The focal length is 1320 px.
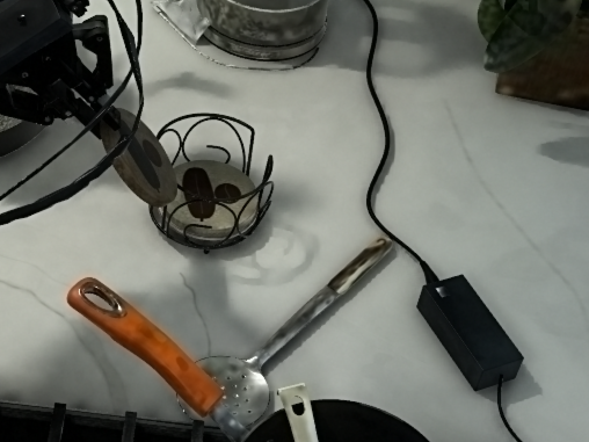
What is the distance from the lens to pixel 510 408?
1221 mm

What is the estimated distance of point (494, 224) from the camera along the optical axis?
1388 mm

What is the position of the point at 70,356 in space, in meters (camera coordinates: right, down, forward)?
(-0.203, 0.123, 1.189)

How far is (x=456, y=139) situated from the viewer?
1474 mm

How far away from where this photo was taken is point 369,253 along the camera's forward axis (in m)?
1.31

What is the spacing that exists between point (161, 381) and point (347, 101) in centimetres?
45.2

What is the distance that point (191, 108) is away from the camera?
144.9 centimetres

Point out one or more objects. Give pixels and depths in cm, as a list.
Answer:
- black power adapter (482, 362): 121.2 cm

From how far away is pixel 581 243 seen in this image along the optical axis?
1.39 meters

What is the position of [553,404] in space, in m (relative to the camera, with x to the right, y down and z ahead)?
(0.238, 0.169, 1.233)

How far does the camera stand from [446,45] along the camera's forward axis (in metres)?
1.59

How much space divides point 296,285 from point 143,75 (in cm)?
33.9

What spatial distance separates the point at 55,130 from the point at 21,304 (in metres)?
0.24

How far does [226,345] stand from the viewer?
4.020 feet

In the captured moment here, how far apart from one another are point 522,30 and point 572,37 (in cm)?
9.0
